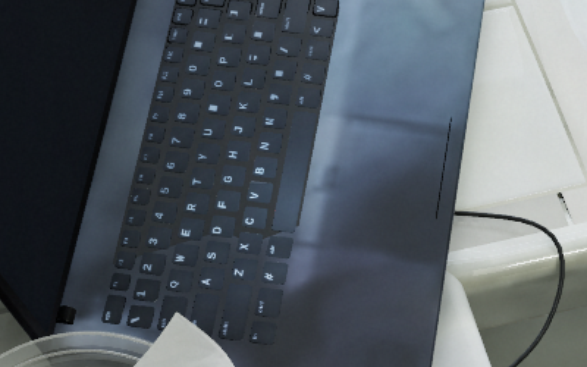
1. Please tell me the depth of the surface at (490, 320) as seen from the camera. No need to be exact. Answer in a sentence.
The camera is 151 centimeters from the surface at (490, 320).
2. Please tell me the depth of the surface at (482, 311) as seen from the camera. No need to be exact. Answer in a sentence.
The camera is 150 centimeters from the surface at (482, 311).
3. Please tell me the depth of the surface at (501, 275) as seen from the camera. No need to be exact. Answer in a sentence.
The camera is 148 centimeters from the surface at (501, 275).
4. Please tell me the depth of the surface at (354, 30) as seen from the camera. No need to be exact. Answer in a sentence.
The camera is 156 centimeters from the surface at (354, 30).
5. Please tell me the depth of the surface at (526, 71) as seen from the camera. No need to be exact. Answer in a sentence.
The camera is 157 centimeters from the surface at (526, 71).
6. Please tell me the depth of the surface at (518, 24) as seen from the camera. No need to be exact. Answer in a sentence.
The camera is 160 centimeters from the surface at (518, 24).
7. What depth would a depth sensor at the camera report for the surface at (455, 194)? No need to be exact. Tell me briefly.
149 centimeters.
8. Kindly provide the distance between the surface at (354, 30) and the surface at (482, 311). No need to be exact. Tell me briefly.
Approximately 20 centimeters.
